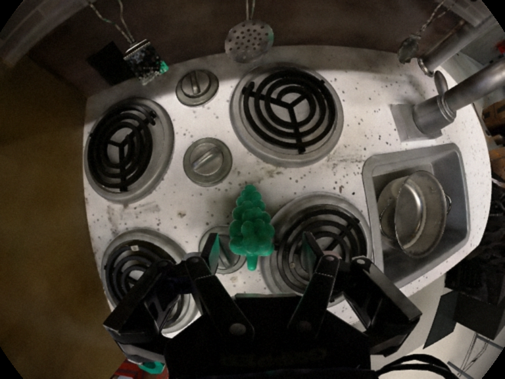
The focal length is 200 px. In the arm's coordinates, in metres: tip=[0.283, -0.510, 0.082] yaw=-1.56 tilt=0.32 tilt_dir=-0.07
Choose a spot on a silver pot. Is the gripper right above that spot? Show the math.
Silver pot: at (409, 196)
Going straight down, the gripper lands at: (259, 239)
Error right in the image ≈ 0.273 m
Error up in the image ≈ 0.038 m
Image right, in the arm's axes = (cos(yaw), sin(yaw)) = (cos(-1.56), sin(-1.56)) = (0.011, -1.000)
Image up, in the arm's axes = (-sin(yaw), cos(yaw)) = (1.000, 0.011)
Move = error right × image right + error up × image up = 0.273 × (0.011, -1.000) + 0.038 × (1.000, 0.011) = (0.041, -0.273) m
New position = tip + move = (0.283, -0.510) + (0.041, -0.273) = (0.324, -0.783) m
Distance to move = √(0.041² + (-0.273)²) = 0.276 m
Lined up (within 0.02 m)? 0.276 ≥ 0.02, so no
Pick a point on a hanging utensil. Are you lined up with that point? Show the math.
Hanging utensil: at (407, 46)
Going straight down, the gripper lands at: (259, 239)
Error right in the image ≈ 0.180 m
Error up in the image ≈ 0.213 m
Image right, in the arm's axes = (cos(yaw), sin(yaw)) = (cos(-1.56), sin(-1.56)) = (0.011, -1.000)
Image up, in the arm's axes = (-sin(yaw), cos(yaw)) = (1.000, 0.011)
Move = error right × image right + error up × image up = 0.180 × (0.011, -1.000) + 0.213 × (1.000, 0.011) = (0.215, -0.178) m
New position = tip + move = (0.283, -0.510) + (0.215, -0.178) = (0.498, -0.688) m
Distance to move = √(0.215² + (-0.178)²) = 0.279 m
Lined up (within 0.02 m)? 0.279 ≥ 0.02, so no
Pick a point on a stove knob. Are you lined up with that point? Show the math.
Stove knob: at (204, 158)
Going straight down, the gripper lands at: (259, 239)
Error right in the image ≈ -0.052 m
Error up in the image ≈ 0.074 m
Image right, in the arm's axes = (cos(yaw), sin(yaw)) = (cos(-1.56), sin(-1.56)) = (0.011, -1.000)
Image up, in the arm's axes = (-sin(yaw), cos(yaw)) = (1.000, 0.011)
Move = error right × image right + error up × image up = -0.052 × (0.011, -1.000) + 0.074 × (1.000, 0.011) = (0.073, 0.053) m
New position = tip + move = (0.283, -0.510) + (0.073, 0.053) = (0.356, -0.457) m
Distance to move = √(0.073² + 0.053²) = 0.090 m
Lined up (within 0.02 m)? 0.090 ≥ 0.02, so no
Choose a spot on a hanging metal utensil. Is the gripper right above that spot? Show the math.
Hanging metal utensil: at (228, 37)
Going straight down, the gripper lands at: (259, 239)
Error right in the image ≈ -0.027 m
Error up in the image ≈ 0.166 m
Image right, in the arm's axes = (cos(yaw), sin(yaw)) = (cos(-1.56), sin(-1.56)) = (0.011, -1.000)
Image up, in the arm's axes = (-sin(yaw), cos(yaw)) = (1.000, 0.011)
Move = error right × image right + error up × image up = -0.027 × (0.011, -1.000) + 0.166 × (1.000, 0.011) = (0.166, 0.029) m
New position = tip + move = (0.283, -0.510) + (0.166, 0.029) = (0.449, -0.481) m
Distance to move = √(0.166² + 0.029²) = 0.169 m
Lined up (within 0.02 m)? 0.169 ≥ 0.02, so no
